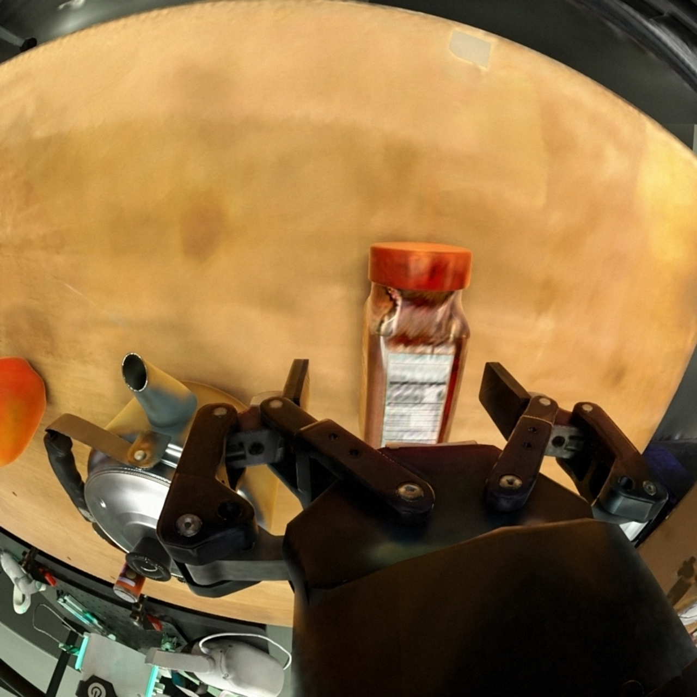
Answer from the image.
Comparing how far pixel (148, 67) and the hand controller near (37, 584) are from the camera, the nearer is pixel (148, 67).
The scene depth at the headset near (236, 665) is 335 mm.
Pixel (273, 608) sits 321 mm from the camera.
From the lens, pixel (453, 543) is about 65 mm away.
Looking through the camera, pixel (134, 323) is about 175 mm away.
The z-distance from the camera to pixel (80, 242) is 153 mm.
